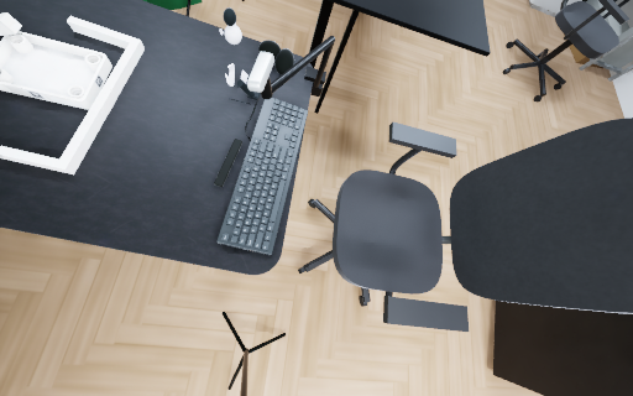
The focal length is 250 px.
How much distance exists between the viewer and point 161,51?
71.6cm

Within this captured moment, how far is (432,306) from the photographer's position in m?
0.73

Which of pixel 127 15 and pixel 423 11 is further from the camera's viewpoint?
pixel 423 11

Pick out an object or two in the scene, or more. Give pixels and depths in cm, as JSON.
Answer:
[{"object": "keyboard", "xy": [267, 196], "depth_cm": 65.3}, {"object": "long black bar", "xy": [233, 156], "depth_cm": 66.3}]

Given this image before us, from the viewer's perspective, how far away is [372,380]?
1.28 meters

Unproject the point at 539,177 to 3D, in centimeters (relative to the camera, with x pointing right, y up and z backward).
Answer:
(65.0, 5.9, -73.9)

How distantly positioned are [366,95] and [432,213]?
1.09m

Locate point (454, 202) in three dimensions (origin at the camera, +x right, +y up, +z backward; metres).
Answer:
(0.538, -0.017, -0.991)

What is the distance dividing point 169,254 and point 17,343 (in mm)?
1056

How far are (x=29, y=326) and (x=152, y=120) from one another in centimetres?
110.0

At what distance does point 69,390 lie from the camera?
100.3cm

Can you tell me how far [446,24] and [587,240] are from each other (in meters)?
0.96

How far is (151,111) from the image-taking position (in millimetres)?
659

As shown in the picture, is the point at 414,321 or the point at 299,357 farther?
the point at 299,357

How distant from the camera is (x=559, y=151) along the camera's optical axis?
27.91 inches

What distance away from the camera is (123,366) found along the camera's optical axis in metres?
1.06

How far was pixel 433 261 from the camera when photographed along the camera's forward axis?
1.02 meters

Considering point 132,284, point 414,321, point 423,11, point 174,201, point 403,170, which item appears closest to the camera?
point 174,201
